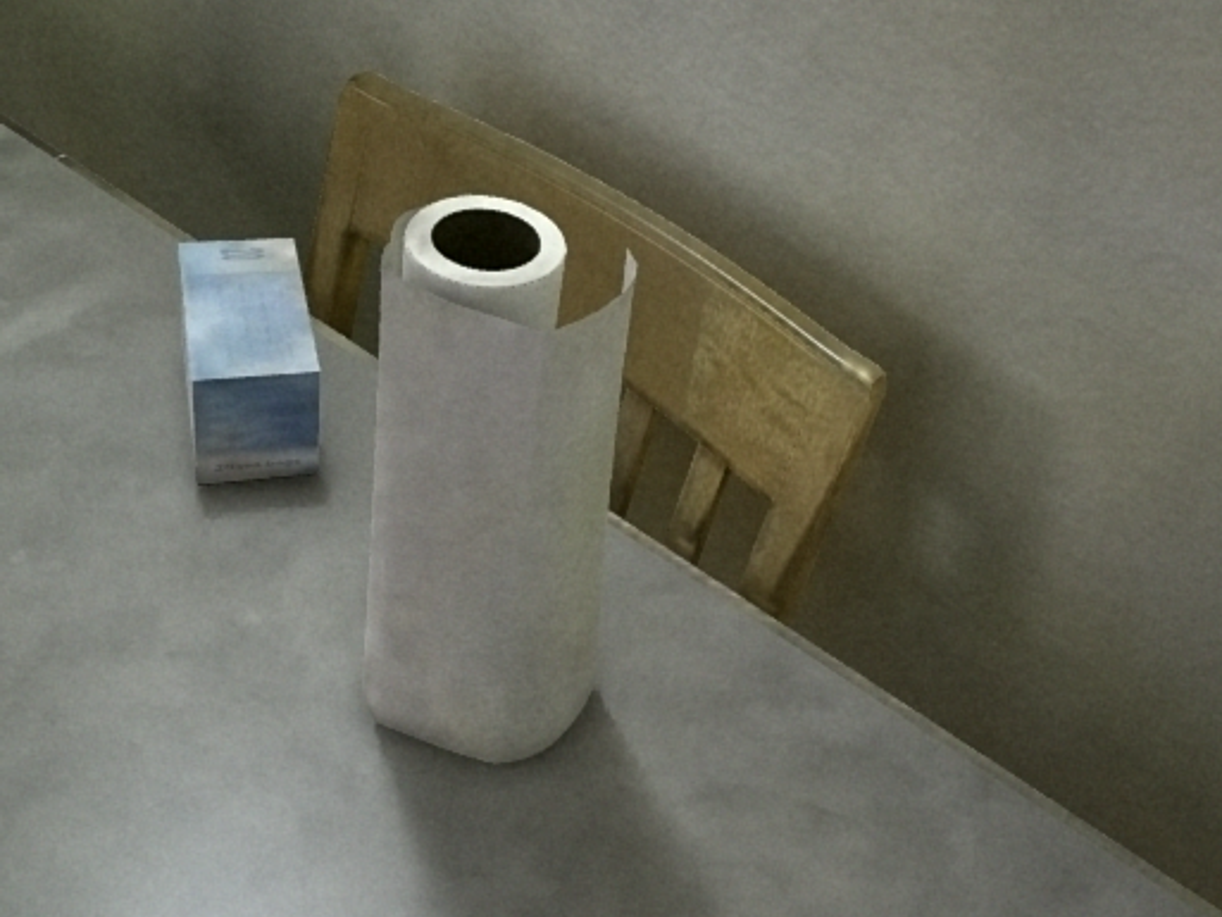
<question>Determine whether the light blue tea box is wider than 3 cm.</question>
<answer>Yep</answer>
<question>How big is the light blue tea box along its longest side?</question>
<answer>14.7 cm</answer>
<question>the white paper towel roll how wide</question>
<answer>10.4 cm</answer>
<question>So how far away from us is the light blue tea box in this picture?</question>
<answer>84.3 cm</answer>
